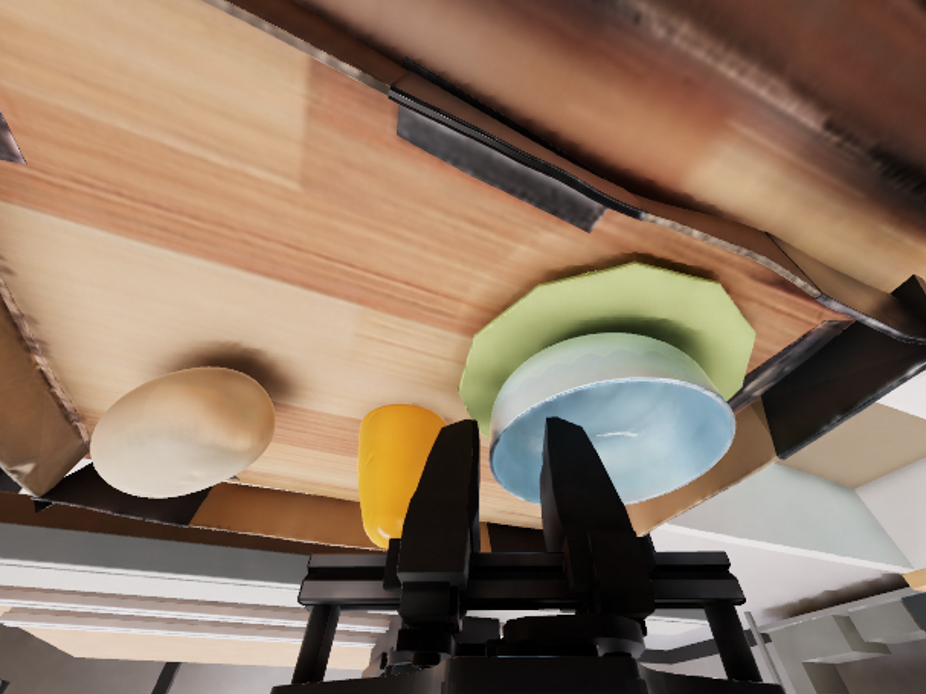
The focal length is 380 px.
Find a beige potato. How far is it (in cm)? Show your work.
Position in the image: (203, 421)
Opposite edges: (163, 375), (201, 489)
Size in the image = sqrt((201 - 163)^2 + (489 - 375)^2) = 120 px
Actual size ≈ 3.7 cm
Distance from the camera = focal length * actual size / size in the image = 380 * 3.7 / 120 = 11.7 cm
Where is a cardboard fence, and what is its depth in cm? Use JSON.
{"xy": [913, 328], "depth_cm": 9.9}
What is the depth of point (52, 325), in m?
0.120
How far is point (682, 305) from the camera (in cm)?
11.0
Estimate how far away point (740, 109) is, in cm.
8.1
